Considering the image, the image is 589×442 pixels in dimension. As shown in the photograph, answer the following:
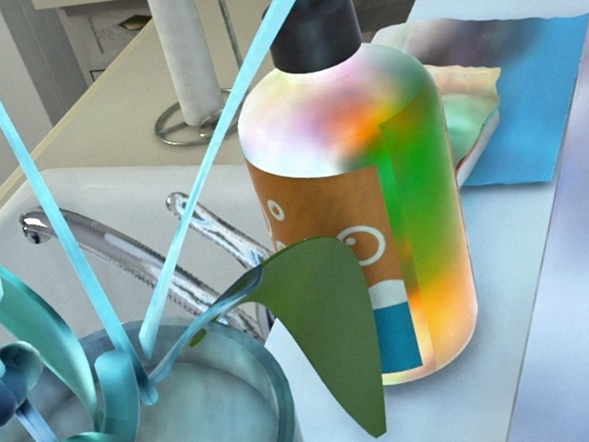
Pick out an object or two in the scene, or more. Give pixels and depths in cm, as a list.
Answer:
- wire paper towel holder [237,58]: 109.2 cm
- potted plant [141,420]: 22.3 cm
- white paper towel roll [196,83]: 105.8 cm

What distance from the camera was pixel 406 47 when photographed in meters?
0.538

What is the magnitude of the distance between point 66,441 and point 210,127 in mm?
911

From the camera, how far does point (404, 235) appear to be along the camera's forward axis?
0.297 m

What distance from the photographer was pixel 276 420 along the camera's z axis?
21.4 centimetres

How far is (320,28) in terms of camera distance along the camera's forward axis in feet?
0.896

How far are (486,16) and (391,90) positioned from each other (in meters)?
0.296

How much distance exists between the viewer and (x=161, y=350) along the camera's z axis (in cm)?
23.6

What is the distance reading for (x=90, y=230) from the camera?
0.693m

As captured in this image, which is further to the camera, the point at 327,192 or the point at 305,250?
the point at 327,192

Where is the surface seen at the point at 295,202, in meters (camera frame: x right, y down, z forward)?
(0.000, -0.006, 0.290)

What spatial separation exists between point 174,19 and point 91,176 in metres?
0.201

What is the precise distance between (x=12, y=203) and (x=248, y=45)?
1.341 ft

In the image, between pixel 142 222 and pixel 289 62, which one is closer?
pixel 289 62

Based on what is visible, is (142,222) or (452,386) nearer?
(452,386)

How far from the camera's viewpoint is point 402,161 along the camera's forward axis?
28.2cm

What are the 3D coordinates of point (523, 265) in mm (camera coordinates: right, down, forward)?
(90, 18, 375)

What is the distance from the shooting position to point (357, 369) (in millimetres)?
287
